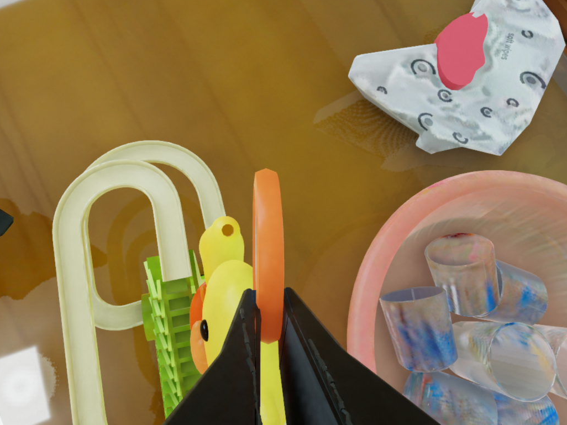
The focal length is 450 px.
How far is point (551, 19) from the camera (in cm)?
44.7
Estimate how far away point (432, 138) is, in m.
0.40
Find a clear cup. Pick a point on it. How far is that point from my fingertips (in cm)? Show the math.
Where the fingertips would meet: pixel (267, 283), depth ≈ 10.7 cm
Clear cup: pixel (502, 352), depth ≈ 37.1 cm
Forward = object depth − fingertip depth = 37.1 − 10.7 = 26.4 cm
Right of the fingertips ≈ 21.1 cm
Down from the fingertips ≈ 13.1 cm
Total distance = √(forward² + right² + down²) = √(26.4² + 21.1² + 13.1²) = 36.2 cm
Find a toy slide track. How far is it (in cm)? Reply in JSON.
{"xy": [206, 307], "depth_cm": 18.9}
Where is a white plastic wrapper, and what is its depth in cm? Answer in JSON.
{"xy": [469, 67], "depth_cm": 40.3}
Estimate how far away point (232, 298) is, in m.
0.18
